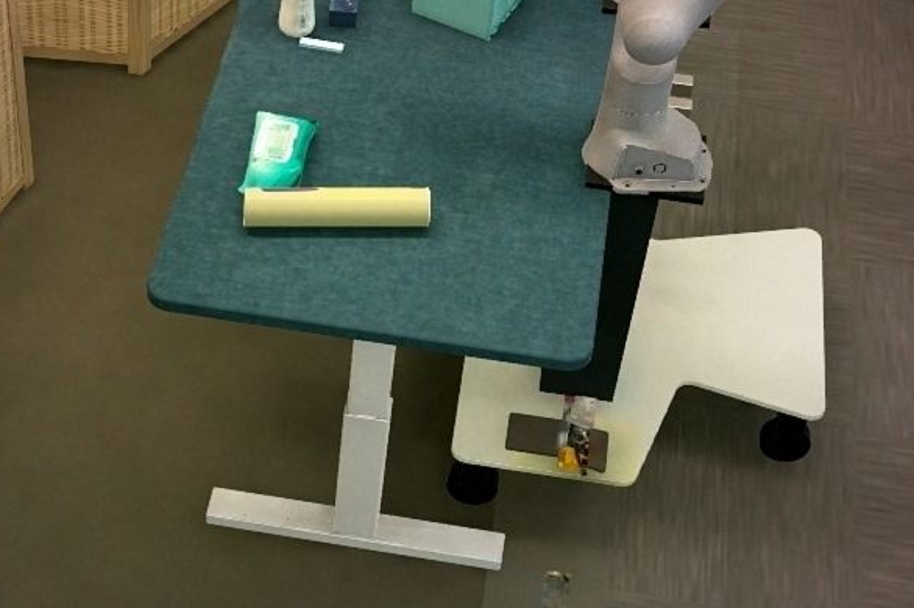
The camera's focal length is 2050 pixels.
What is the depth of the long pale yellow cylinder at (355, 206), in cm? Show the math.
Physical size ≈ 30.1 cm
Endpoints: (243, 206), (428, 206)
Apparent size = 428 - 243 = 185 px
Depth = focal length · physical size / apparent size = 2050 · 30.1 / 185 = 333.5 cm
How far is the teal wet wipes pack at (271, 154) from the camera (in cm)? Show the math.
Physical size ≈ 9.0 cm
Endpoints: (251, 150), (303, 162)
Apparent size = √((303 - 251)² + (162 - 150)²) = 53 px
Depth = focal length · physical size / apparent size = 2050 · 9.0 / 53 = 348.1 cm
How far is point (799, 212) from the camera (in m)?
4.619
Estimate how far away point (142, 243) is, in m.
4.391
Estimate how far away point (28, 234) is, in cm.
438.6
